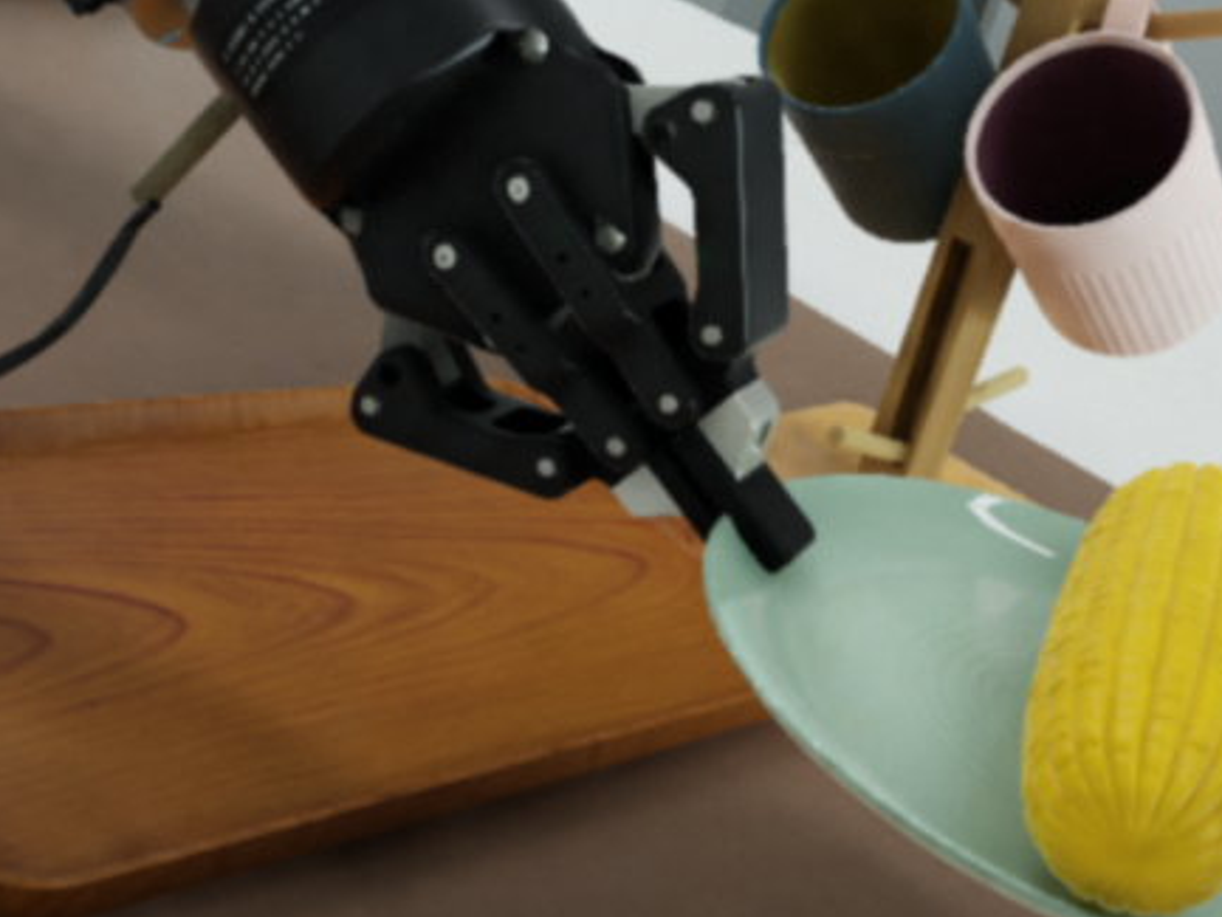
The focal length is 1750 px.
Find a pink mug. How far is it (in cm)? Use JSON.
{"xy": [1127, 134], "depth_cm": 65.3}
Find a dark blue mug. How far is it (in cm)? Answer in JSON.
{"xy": [881, 77], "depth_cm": 72.8}
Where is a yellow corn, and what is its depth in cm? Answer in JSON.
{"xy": [1172, 788], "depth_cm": 29.1}
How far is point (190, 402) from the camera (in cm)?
59.9
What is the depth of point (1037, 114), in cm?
63.5
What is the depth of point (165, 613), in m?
0.498
